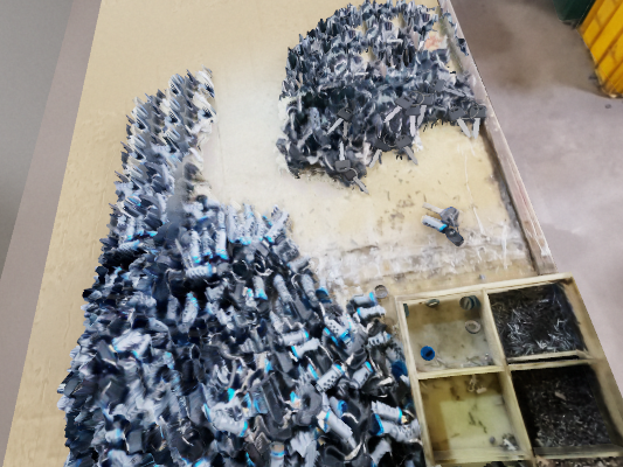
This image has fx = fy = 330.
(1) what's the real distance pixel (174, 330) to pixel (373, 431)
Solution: 0.246 m.
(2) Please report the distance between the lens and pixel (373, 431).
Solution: 0.313 m.
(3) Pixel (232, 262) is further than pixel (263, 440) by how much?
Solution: 0.103 m.
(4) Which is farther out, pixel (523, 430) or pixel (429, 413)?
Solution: Pixel (429, 413).
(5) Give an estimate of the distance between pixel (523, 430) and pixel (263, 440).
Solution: 0.240 m.
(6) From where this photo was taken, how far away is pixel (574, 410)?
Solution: 0.321 m.
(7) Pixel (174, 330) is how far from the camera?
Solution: 0.395 m.
